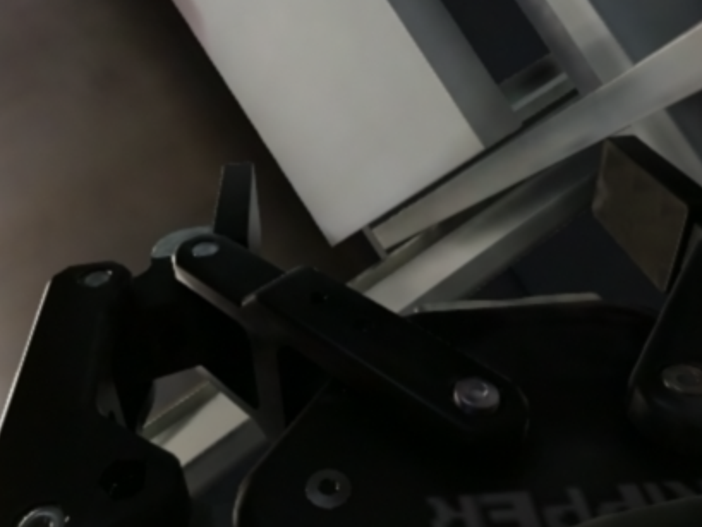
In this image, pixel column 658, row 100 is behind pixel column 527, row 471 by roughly 0.160 meters.
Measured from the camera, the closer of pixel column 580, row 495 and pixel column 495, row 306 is pixel column 580, row 495.
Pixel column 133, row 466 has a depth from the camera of 0.075 meters.
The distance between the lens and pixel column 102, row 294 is 0.101 meters.
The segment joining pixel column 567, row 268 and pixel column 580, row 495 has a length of 0.413 meters.
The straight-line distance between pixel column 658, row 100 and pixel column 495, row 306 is 0.174 meters.
